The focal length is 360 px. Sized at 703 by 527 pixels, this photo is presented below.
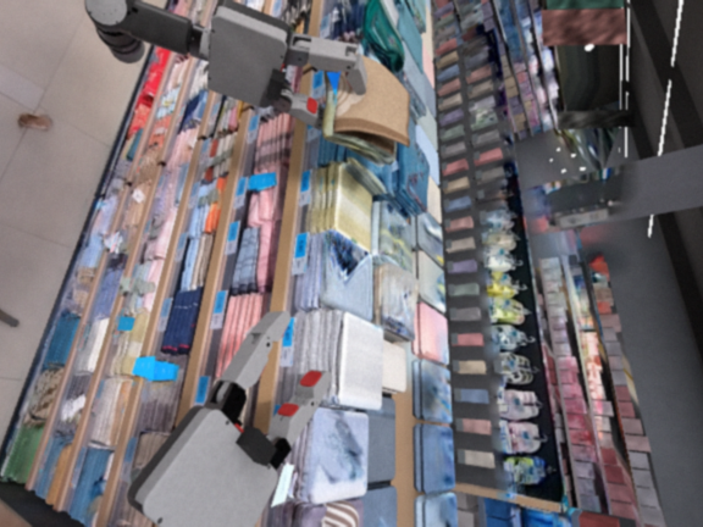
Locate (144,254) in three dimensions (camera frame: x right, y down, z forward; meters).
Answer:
(-0.754, -0.033, 1.213)

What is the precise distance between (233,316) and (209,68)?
550 millimetres

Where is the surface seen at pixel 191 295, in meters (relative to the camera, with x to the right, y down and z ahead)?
(-0.471, 0.094, 0.990)

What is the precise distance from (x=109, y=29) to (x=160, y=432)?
34.99 inches

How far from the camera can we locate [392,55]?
3.372ft

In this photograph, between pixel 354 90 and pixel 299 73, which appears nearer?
pixel 354 90

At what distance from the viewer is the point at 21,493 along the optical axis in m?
1.110

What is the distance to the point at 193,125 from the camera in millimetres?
1387

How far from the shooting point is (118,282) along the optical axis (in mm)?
1262

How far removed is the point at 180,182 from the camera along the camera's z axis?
124.2 cm

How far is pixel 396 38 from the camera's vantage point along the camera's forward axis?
107.4 centimetres

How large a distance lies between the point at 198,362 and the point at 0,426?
46.65 inches

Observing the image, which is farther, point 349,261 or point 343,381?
point 349,261

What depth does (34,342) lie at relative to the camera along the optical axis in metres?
1.376

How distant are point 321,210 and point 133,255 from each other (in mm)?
815

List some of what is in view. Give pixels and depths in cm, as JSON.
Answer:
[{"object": "pale blue towel", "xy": [336, 467], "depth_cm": 64.0}, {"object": "tan towel", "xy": [371, 109], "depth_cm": 61.6}]

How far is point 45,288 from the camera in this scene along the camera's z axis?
1438 mm
